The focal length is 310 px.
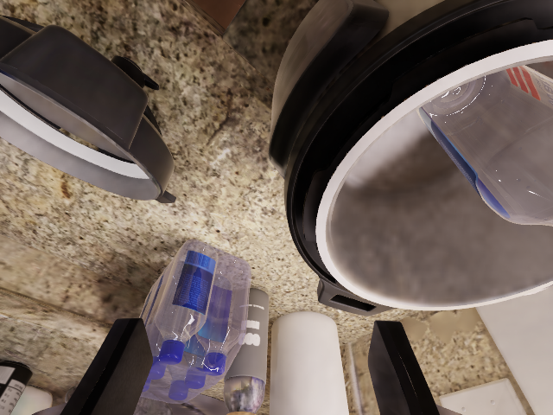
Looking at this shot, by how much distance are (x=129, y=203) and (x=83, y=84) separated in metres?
0.28

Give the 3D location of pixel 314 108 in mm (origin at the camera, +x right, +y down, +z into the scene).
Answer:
(21, -55, 170)

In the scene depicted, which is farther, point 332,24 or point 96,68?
point 96,68

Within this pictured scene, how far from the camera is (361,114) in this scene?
0.16m

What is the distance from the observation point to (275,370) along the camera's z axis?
0.59 metres

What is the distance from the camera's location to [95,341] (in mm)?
492

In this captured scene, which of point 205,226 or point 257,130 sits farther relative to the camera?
point 205,226

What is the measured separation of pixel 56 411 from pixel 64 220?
0.49m

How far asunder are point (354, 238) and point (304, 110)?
0.13 metres

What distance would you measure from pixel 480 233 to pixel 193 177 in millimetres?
336

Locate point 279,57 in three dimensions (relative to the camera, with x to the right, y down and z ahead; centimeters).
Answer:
(0.3, -15.6, 31.9)

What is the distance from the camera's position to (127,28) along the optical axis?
30.3 cm

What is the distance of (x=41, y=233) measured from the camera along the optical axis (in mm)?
500

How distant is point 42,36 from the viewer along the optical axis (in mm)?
199

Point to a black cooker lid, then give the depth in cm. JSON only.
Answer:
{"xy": [103, 113], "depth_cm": 21.3}

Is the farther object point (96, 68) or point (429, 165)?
point (429, 165)

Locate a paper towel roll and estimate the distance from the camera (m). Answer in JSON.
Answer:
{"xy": [295, 358], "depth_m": 0.575}

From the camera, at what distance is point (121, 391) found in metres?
0.08

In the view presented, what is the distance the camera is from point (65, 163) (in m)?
0.39
